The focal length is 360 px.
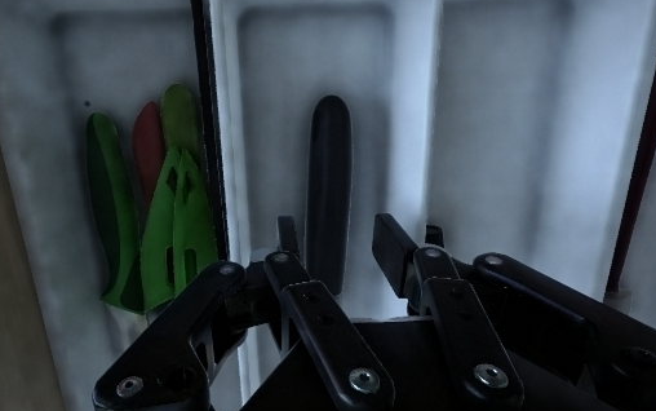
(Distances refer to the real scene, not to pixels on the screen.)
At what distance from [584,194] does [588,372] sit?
13.8 centimetres

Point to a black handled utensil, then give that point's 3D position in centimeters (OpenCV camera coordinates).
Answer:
(331,175), at (-0.1, -1.6, 18.8)

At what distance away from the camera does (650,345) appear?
0.097 m

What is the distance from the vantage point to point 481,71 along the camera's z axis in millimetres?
211

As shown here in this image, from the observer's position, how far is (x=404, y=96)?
0.187 meters

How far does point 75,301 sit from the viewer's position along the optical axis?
0.179m

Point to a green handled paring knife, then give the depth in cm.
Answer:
(186, 133), 18.5 cm

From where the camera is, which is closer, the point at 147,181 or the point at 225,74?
the point at 225,74

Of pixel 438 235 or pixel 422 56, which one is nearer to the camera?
pixel 422 56

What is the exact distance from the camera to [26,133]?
0.145 m

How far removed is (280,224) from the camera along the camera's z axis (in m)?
0.154

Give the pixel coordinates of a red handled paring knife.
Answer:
[151,164]

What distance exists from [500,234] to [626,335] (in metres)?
0.148

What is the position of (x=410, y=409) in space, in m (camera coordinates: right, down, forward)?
(0.015, 0.040, 0.075)

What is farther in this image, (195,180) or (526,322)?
(195,180)

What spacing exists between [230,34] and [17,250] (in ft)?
0.461

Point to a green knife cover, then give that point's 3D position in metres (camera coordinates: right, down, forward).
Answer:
(160, 239), at (-0.097, 0.019, 0.196)

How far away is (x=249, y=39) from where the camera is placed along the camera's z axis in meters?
0.183

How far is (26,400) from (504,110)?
286mm

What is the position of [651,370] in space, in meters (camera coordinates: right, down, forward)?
(0.068, 0.035, 0.089)

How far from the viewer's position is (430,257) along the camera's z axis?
0.425ft
